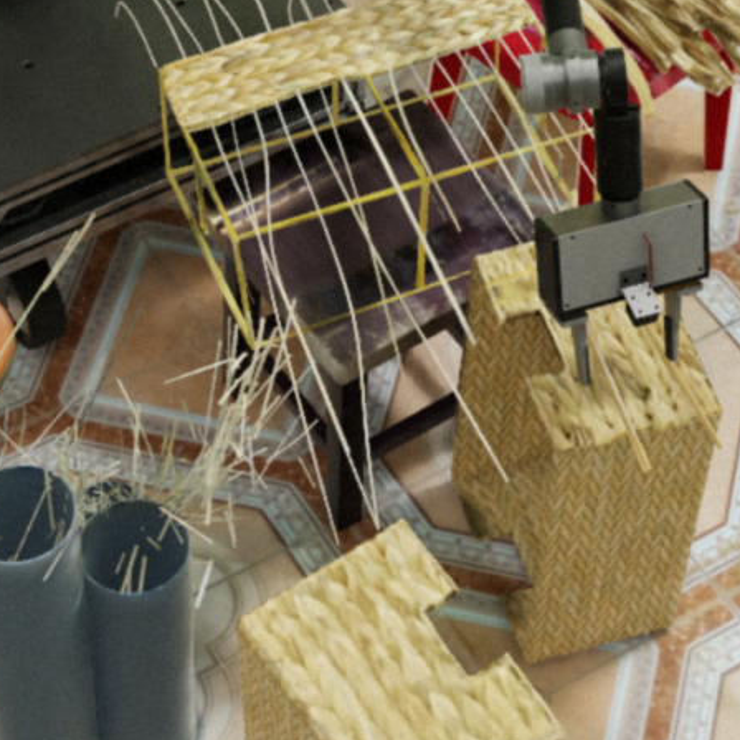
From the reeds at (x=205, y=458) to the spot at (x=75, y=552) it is 0.15 metres.
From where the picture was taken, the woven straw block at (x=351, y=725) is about 2.06 metres away.
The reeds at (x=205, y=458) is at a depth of 2.18 metres.
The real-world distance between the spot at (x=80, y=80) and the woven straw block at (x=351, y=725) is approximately 0.85 metres.
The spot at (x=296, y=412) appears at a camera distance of 2.65 metres.
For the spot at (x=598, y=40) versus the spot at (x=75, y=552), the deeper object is the spot at (x=598, y=40).
